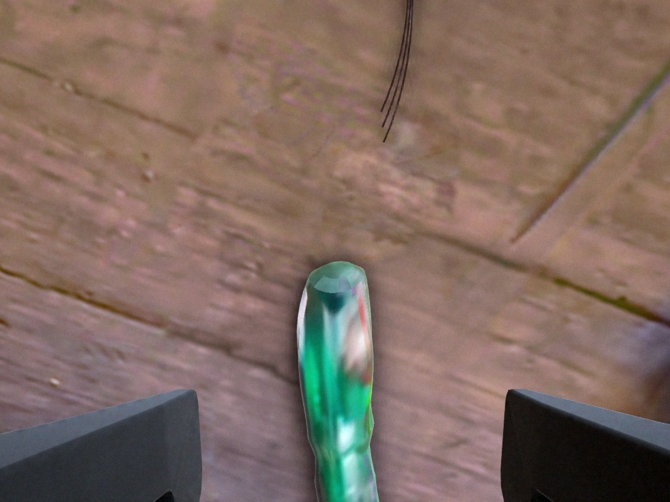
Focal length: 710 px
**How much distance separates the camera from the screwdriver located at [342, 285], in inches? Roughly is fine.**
7in or so.

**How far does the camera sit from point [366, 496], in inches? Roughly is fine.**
The depth is 8in.

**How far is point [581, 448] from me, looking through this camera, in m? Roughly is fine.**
Depth: 0.06m.

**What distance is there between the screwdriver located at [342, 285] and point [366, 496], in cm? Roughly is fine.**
6cm

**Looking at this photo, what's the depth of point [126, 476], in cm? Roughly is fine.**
It's roughly 7cm from the lens.

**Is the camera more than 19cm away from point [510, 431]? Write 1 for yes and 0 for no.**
0

